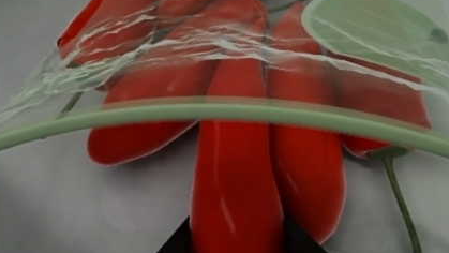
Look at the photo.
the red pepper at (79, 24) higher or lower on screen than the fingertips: Higher.
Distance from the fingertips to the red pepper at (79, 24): 4.7 in.
